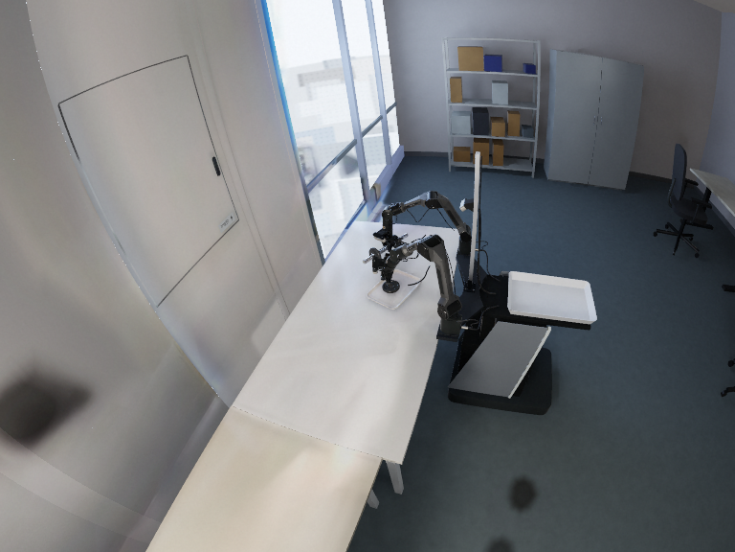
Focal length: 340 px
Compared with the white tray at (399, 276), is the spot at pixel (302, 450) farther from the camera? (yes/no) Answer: no
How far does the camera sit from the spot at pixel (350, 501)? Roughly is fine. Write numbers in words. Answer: ninety-seven centimetres
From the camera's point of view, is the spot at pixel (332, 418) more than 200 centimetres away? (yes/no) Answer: no
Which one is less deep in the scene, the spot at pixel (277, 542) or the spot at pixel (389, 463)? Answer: the spot at pixel (277, 542)
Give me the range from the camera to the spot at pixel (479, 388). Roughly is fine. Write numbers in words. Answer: one hundred eighty-seven centimetres
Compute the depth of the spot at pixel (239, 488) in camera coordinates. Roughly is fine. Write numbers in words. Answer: one hundred three centimetres
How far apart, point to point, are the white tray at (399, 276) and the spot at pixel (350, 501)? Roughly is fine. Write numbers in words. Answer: one hundred seventeen centimetres
